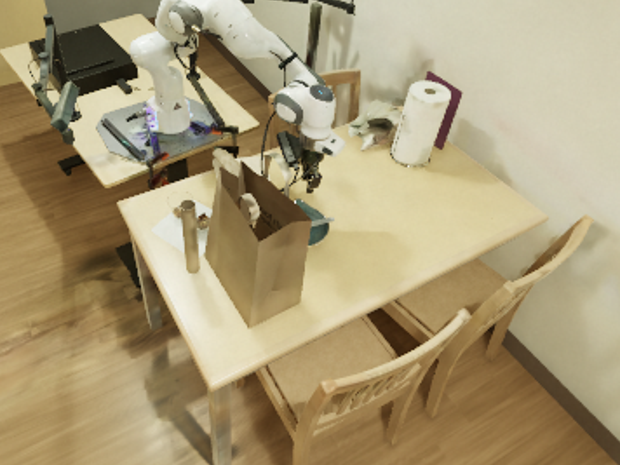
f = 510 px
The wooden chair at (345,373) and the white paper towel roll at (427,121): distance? About 0.91 metres.
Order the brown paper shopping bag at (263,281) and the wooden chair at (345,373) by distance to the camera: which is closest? The brown paper shopping bag.
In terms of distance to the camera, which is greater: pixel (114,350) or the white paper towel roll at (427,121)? Pixel (114,350).
